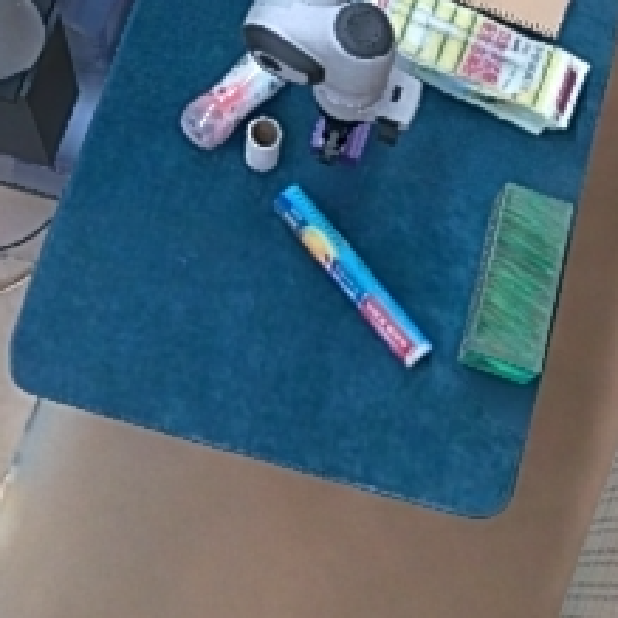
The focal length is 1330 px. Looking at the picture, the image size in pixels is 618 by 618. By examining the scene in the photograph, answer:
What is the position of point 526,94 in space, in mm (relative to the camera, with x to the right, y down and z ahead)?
(312, -308, 1874)

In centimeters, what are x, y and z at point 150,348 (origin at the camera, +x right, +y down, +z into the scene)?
(-21.2, 5.1, 183.4)

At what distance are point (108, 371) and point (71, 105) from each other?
58.7 cm

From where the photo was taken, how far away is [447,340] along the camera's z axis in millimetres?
1865

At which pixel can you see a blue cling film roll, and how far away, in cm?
(331, 252), 183.4 cm

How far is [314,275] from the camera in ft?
6.138

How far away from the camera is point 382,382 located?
1.847m

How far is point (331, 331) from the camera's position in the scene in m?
1.856

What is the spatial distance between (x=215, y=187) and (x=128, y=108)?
0.170 meters

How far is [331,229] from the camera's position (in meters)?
1.845

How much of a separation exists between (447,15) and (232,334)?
551 millimetres

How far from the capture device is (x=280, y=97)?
6.304 ft

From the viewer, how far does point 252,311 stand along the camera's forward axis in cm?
185.4

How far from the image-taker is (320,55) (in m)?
1.493
